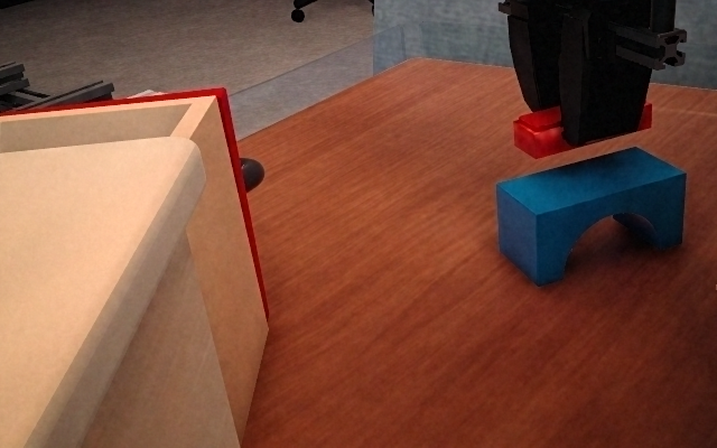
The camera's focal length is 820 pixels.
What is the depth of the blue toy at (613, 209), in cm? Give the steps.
True span ≈ 6.7 cm
Endpoints: (498, 240), (685, 190)
Span in the image = √((685 − 498)² + (240 − 190)²) = 194 px
Depth = focal length × true span / span in the image = 820 × 6.7 / 194 = 28.3 cm
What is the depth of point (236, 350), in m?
0.23
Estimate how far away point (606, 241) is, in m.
0.30
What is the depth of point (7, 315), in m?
0.10
